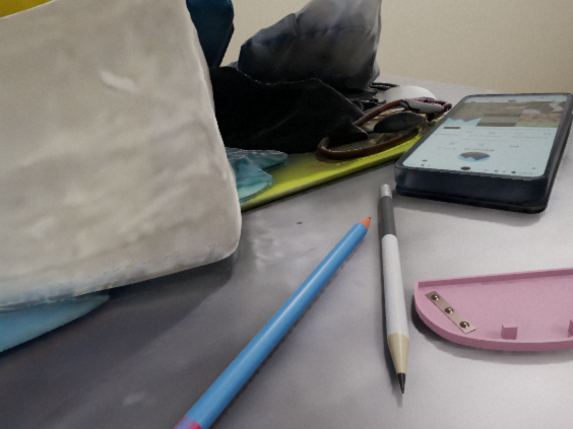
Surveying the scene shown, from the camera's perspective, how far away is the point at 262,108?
34.6 cm

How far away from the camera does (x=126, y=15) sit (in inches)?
4.99

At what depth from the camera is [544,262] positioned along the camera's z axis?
0.146 meters

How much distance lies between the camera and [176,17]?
0.131 meters

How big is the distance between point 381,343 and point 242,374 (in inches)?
1.88

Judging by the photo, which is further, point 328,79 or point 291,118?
point 328,79

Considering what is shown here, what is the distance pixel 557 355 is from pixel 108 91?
0.560 feet

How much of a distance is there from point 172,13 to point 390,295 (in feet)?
0.406

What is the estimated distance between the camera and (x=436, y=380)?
11.1 centimetres

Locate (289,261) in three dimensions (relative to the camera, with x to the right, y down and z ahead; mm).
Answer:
(2, 23, 184)

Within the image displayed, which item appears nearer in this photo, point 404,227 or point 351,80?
point 404,227

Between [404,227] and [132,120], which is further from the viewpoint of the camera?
[404,227]

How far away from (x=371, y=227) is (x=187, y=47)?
4.69 inches

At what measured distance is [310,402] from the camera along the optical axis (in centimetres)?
11.4

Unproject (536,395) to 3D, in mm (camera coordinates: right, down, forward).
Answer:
(70, 50, 101)

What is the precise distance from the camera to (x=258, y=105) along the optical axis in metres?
0.345

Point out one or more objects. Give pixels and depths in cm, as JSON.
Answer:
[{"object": "pink cover", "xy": [532, 300], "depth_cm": 12.7}, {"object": "smartphone", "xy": [470, 162], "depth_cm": 20.1}, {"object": "brown cord", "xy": [338, 155], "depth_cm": 27.2}, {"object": "white pencil", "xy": [393, 315], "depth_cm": 12.8}]

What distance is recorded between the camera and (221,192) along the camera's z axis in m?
0.158
